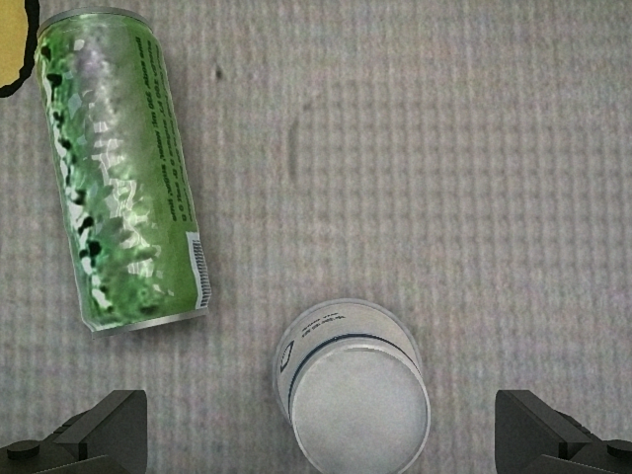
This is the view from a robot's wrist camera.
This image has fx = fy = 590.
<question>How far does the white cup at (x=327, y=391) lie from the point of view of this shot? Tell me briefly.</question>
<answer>Maybe 21.5 cm.</answer>
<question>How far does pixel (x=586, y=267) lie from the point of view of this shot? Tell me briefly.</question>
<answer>Maybe 29.4 cm.</answer>
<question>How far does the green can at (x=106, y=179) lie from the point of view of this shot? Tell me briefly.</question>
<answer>Maybe 24.3 cm.</answer>
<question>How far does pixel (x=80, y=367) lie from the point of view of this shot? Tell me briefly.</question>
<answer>Maybe 29.3 cm.</answer>
